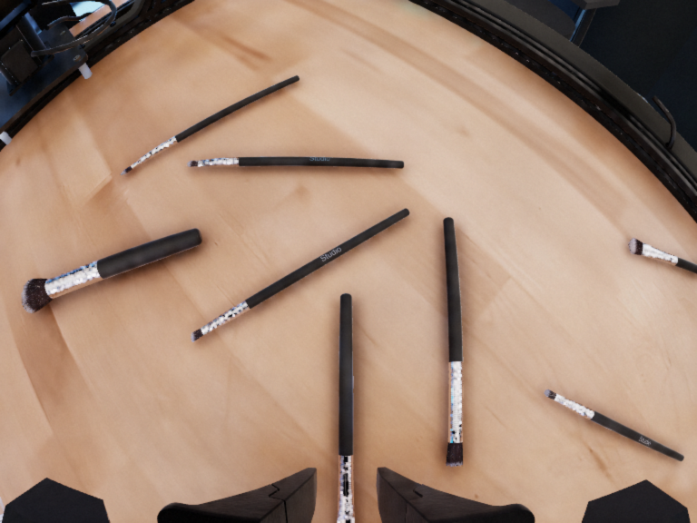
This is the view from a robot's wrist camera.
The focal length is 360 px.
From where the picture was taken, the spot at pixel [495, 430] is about 165 mm away.
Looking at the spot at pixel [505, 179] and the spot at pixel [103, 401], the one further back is the spot at pixel [505, 179].
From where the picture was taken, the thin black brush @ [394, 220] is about 203 mm away.
